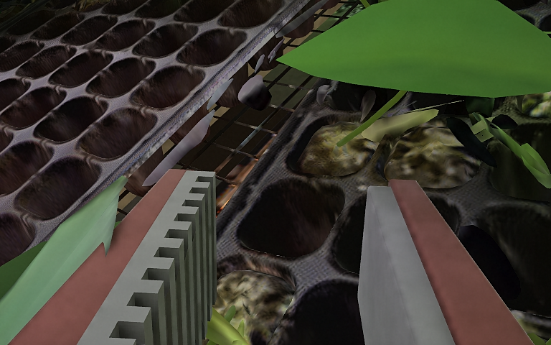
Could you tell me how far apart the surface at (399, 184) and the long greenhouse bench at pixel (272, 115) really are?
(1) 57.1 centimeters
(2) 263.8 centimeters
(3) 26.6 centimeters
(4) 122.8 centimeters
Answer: 3
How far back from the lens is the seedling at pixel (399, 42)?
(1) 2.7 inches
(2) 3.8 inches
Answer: 1
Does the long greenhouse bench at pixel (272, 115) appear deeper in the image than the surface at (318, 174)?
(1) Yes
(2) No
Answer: 1
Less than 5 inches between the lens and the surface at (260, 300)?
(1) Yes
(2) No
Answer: 2
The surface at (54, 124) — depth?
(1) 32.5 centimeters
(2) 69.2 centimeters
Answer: 1
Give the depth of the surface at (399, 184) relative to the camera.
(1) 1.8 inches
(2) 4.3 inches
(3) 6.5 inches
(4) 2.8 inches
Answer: 4
